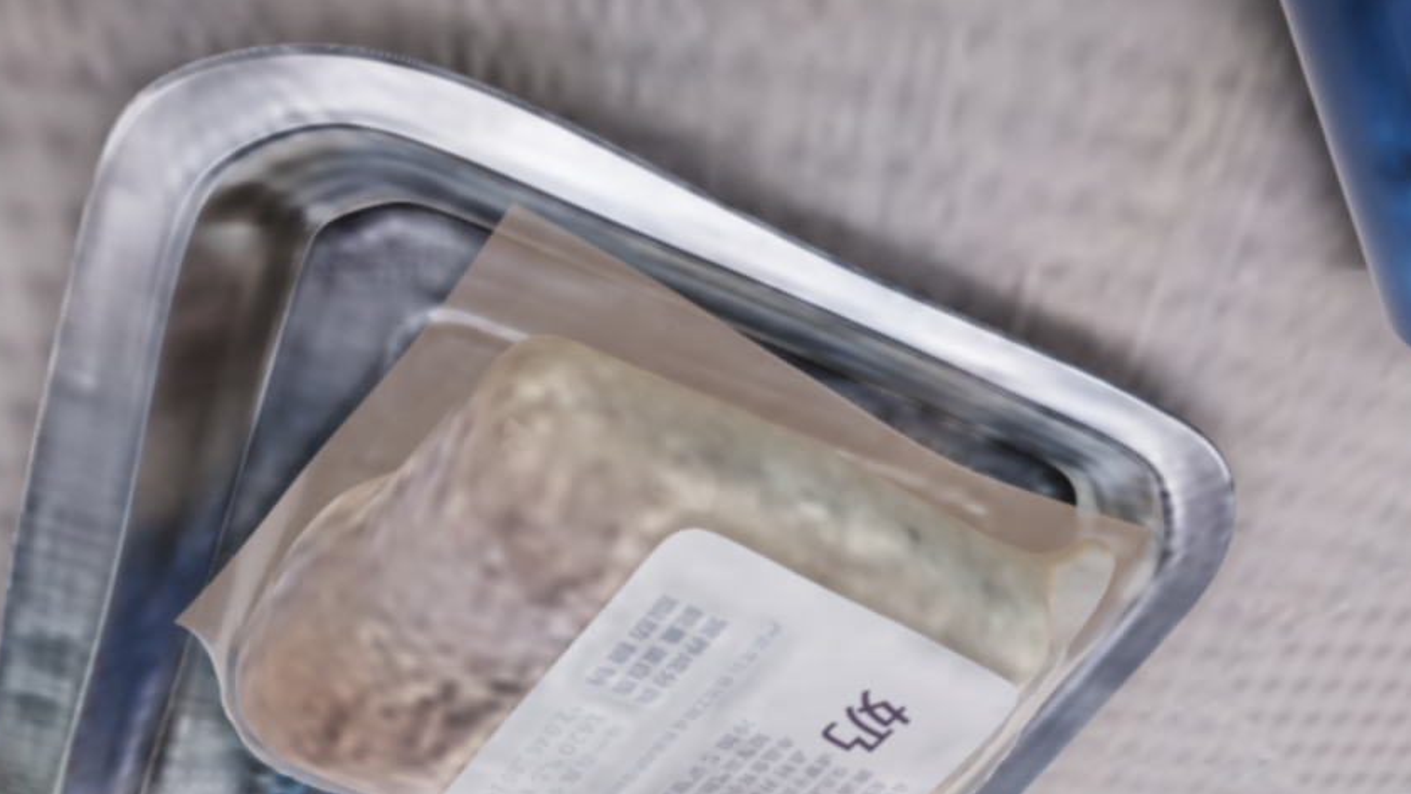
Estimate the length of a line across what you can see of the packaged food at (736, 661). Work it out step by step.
Actual span ≈ 12.5 cm
Edges: (321, 448), (982, 788)
Span in pixels = √((982 - 321)² + (788 - 448)²) = 743 px
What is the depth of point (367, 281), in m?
0.151
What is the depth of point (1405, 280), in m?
0.145
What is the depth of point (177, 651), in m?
0.183
